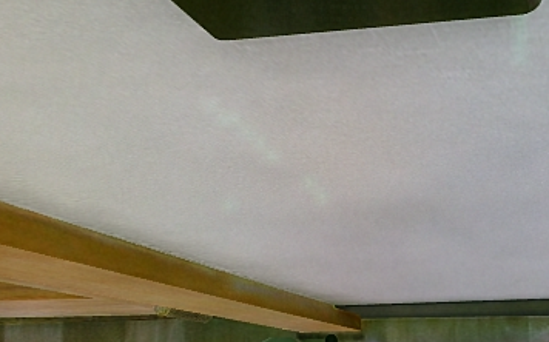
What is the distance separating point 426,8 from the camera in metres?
0.21

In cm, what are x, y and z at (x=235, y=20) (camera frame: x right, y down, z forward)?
(-0.8, -2.9, 22.1)

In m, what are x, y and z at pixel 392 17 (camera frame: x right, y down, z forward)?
(0.023, -0.030, 0.219)

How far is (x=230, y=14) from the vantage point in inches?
8.56

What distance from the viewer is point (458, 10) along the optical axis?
0.21 m

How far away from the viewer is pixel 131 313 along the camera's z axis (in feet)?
3.66

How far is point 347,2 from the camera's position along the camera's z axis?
0.21 metres

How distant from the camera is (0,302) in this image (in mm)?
983

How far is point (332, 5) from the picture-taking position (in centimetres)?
21.2

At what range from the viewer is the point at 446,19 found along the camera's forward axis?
0.22 m

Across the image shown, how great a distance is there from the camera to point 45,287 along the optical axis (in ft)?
2.74

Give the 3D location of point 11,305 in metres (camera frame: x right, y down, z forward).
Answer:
(-0.233, 0.120, 1.018)
